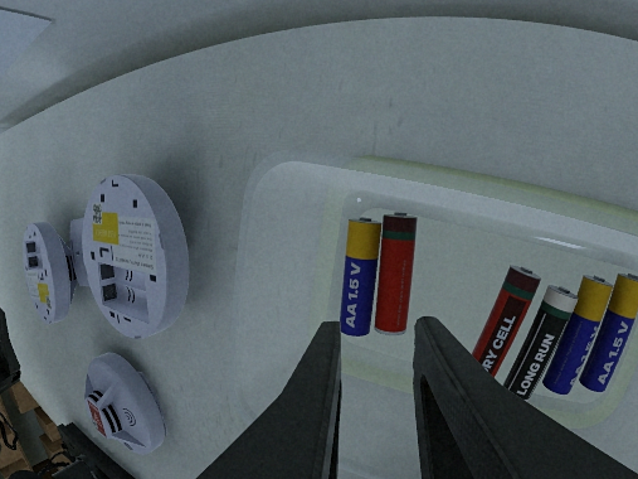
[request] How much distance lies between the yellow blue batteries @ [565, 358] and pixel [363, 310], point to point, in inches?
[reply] 3.5
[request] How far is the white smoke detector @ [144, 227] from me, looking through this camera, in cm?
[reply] 16.4
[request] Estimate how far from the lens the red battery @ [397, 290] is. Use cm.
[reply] 13.4
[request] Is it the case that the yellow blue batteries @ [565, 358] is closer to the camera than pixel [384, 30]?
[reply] yep
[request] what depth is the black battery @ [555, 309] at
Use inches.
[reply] 4.2
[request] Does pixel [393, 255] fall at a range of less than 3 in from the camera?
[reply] nope
